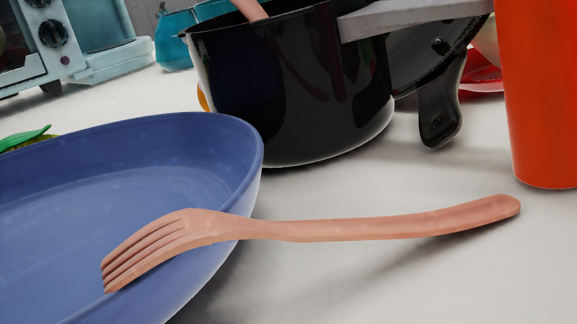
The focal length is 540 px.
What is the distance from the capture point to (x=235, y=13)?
35.5cm

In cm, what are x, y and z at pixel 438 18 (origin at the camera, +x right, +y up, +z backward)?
(6.5, 6.3, -23.5)

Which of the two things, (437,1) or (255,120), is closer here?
(437,1)

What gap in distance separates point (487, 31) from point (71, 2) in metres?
0.74

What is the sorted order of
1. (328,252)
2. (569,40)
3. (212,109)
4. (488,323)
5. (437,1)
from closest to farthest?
(488,323), (569,40), (328,252), (437,1), (212,109)

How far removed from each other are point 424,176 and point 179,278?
132 millimetres

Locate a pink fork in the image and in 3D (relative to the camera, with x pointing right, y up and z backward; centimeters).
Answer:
(215, 224), at (-2.1, -1.8, -15.7)

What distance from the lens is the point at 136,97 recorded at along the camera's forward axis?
0.63 m

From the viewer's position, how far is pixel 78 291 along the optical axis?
0.680ft

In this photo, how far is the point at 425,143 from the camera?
271mm

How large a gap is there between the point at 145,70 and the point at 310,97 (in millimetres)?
623

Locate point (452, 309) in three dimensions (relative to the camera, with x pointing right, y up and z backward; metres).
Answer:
(0.049, -0.044, -0.160)

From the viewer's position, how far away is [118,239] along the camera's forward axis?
9.58 inches

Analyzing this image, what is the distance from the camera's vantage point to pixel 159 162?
0.32 metres

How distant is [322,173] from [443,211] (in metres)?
0.10

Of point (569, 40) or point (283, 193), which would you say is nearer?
point (569, 40)

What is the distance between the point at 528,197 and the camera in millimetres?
208

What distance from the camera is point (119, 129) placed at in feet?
1.12
